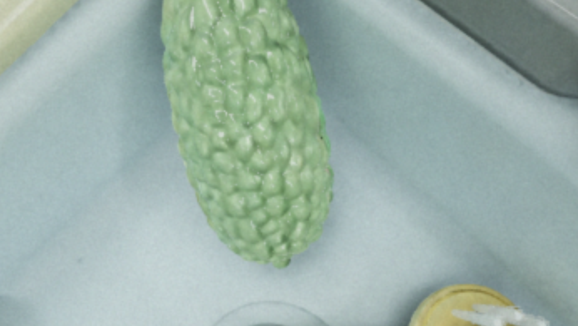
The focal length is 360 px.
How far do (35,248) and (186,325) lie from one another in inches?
2.49

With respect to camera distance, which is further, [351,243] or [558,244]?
[351,243]

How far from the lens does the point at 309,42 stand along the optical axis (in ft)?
0.38

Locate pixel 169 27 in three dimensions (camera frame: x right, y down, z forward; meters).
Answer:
(-0.030, -0.032, 0.088)

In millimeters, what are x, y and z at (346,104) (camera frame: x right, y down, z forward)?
(17, -18, 124)

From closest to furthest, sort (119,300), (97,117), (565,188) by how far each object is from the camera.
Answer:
1. (565,188)
2. (97,117)
3. (119,300)

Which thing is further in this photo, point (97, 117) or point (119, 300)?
point (119, 300)

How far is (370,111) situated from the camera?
11.8cm

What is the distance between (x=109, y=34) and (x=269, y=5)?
4.2 centimetres

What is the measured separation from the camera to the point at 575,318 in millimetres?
111

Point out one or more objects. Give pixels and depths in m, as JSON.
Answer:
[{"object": "green vegetable", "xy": [246, 44], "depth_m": 0.084}, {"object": "yellow dish rack", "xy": [20, 10], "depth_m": 0.082}]

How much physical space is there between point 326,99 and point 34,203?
0.10 meters

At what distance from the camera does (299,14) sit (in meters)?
0.11

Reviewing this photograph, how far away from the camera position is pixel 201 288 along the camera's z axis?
12.8cm

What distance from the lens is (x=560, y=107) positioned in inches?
3.20

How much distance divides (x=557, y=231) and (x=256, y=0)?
0.09 metres

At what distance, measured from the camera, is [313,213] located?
0.340ft

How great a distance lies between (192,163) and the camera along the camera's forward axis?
0.10 meters
